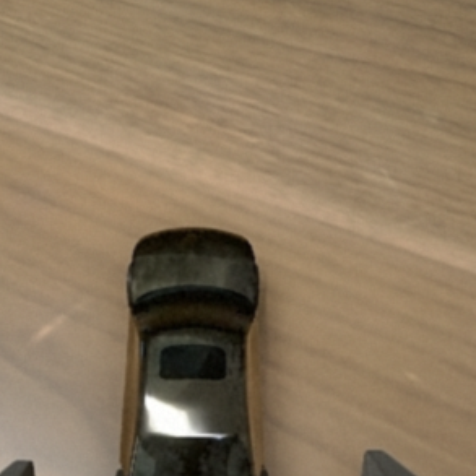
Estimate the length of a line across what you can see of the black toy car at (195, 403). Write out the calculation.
Actual size ≈ 2.8 cm
Edge pixels: (123, 403), (261, 403)
Size in pixels = 261 − 123 = 138 px
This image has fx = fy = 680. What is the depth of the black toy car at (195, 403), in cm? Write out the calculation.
Distance = focal length × actual size / size in pixels = 680 × 2.8 / 138 = 13.8 cm
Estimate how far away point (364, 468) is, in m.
0.108
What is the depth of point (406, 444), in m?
0.144
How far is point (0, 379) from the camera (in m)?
0.150
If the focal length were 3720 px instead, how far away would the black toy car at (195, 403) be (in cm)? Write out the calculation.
Distance = focal length × actual size / size in pixels = 3720 × 2.8 / 138 = 75.5 cm
